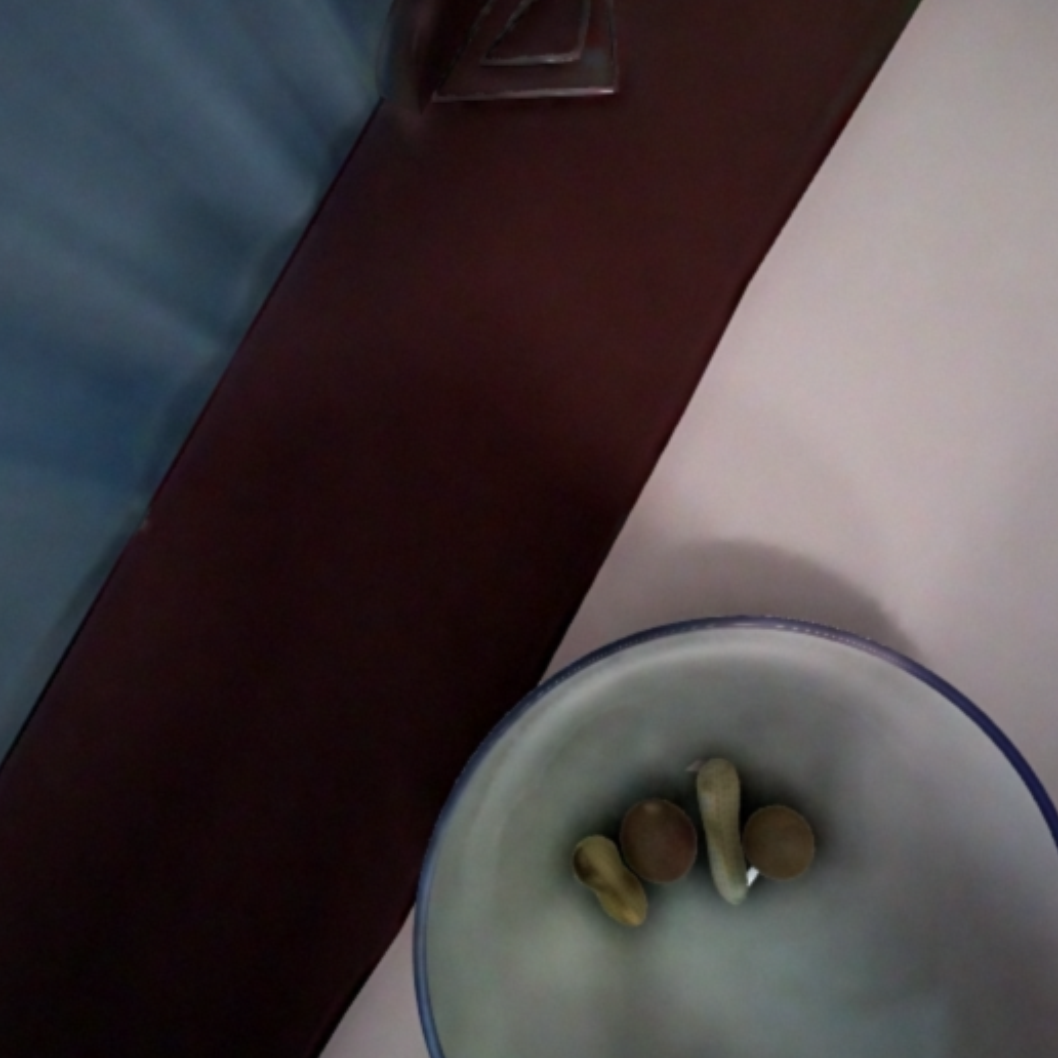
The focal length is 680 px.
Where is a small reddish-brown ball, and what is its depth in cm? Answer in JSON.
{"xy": [661, 831], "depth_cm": 18.5}
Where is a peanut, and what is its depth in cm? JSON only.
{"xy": [724, 831], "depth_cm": 19.3}
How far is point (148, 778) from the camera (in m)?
0.222
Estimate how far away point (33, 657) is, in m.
0.240
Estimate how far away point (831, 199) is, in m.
0.216
